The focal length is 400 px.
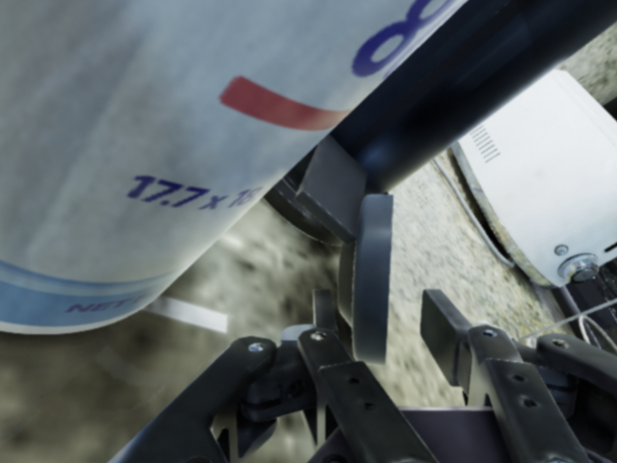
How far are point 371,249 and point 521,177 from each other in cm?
44.7

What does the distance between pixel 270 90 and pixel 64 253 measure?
0.201 feet

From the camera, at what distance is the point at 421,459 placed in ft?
0.229

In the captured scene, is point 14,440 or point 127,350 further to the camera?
point 127,350

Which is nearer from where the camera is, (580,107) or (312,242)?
(312,242)

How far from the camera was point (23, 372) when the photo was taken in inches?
4.61

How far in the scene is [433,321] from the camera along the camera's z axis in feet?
0.493

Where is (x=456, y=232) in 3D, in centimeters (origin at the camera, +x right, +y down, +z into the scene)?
(17.4, 0.2, 47.4)

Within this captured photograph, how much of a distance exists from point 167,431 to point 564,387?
0.107 m

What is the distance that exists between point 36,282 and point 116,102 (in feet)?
0.197

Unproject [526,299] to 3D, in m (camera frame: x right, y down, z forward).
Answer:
(0.283, 0.089, 0.523)

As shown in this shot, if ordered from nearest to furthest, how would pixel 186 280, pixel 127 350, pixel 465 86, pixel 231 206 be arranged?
pixel 231 206 < pixel 127 350 < pixel 186 280 < pixel 465 86

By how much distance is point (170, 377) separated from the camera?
146 millimetres

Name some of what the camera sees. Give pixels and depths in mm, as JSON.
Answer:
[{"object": "dark grey slotted disc", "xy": [374, 216], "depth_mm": 187}, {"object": "toaster", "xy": [560, 228], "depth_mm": 499}, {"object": "grey power cord", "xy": [452, 185], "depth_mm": 562}, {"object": "wire rack", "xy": [531, 336], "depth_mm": 411}]

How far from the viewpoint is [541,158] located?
1.725ft

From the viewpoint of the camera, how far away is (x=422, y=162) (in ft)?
0.810

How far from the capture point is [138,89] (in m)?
0.062

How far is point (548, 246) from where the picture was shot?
1.673 feet
